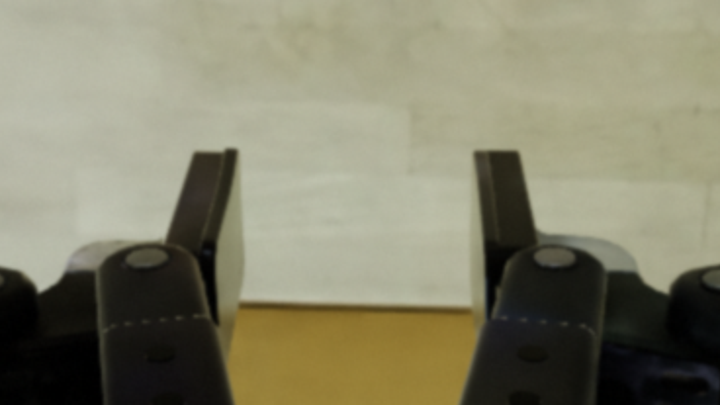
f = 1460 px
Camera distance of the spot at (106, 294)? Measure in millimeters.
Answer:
165 mm
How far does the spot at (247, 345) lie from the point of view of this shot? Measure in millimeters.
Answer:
687 mm
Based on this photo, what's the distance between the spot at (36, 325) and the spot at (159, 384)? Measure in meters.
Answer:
0.035 m
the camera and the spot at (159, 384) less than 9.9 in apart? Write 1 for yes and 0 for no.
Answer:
1
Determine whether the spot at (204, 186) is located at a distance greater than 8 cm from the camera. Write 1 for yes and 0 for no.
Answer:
1
